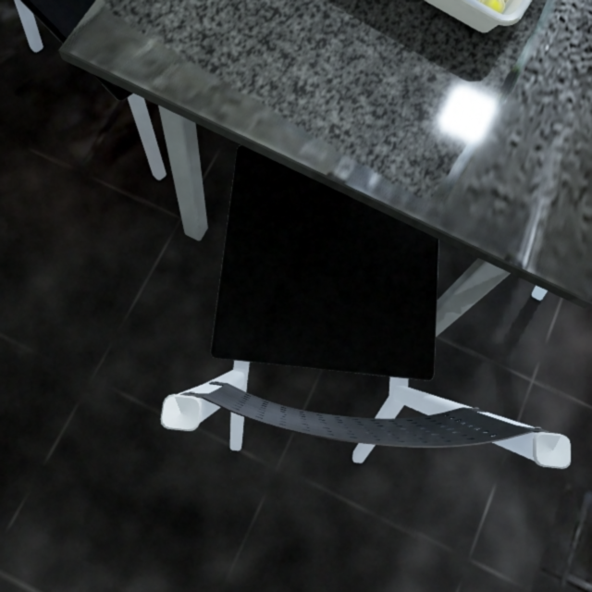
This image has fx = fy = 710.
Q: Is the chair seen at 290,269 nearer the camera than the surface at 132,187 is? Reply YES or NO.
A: YES
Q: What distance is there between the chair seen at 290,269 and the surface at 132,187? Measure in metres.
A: Best guess: 0.60 m.
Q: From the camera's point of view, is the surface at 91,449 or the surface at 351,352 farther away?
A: Probably the surface at 91,449.
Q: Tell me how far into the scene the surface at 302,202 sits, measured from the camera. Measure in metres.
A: Estimated at 1.14 m.
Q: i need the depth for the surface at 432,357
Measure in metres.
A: Estimated at 1.08 m.
